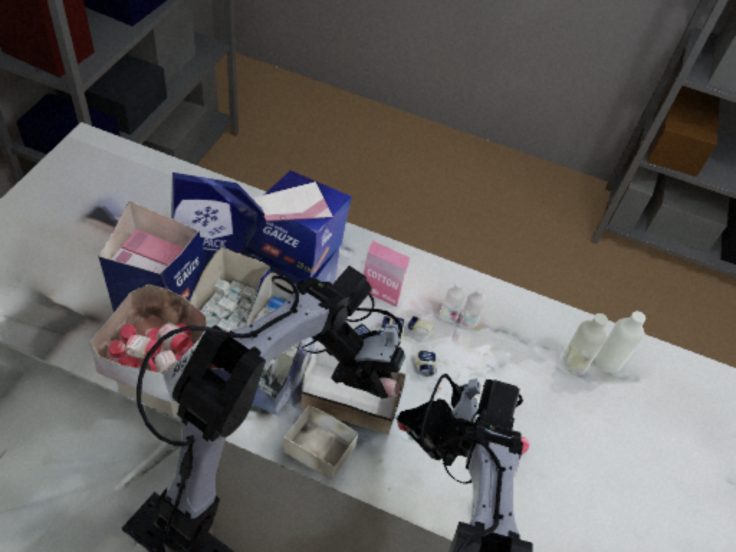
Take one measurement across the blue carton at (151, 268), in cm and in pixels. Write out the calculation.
Actual span ≈ 18.2 cm
Edge pixels: (103, 245), (194, 289)
Span in pixels = √((194 − 103)² + (289 − 245)²) = 101 px
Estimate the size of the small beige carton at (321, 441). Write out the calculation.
Actual span ≈ 11.8 cm
Edge pixels: (293, 424), (347, 457)
Span in pixels = √((347 − 293)² + (457 − 424)²) = 63 px
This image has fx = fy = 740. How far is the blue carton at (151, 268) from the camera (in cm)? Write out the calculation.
Distance = focal length × actual span ÷ span in pixels = 740 × 18.2 ÷ 101 = 133.3 cm
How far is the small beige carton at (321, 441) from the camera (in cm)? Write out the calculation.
Distance = focal length × actual span ÷ span in pixels = 740 × 11.8 ÷ 63 = 138.6 cm
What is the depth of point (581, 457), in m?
1.453
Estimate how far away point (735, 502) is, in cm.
143.0
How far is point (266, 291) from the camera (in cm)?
141.6
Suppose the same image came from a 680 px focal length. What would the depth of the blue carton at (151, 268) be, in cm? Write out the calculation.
Distance = focal length × actual span ÷ span in pixels = 680 × 18.2 ÷ 101 = 122.5 cm
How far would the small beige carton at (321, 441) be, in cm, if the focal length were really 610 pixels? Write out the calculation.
Distance = focal length × actual span ÷ span in pixels = 610 × 11.8 ÷ 63 = 114.3 cm
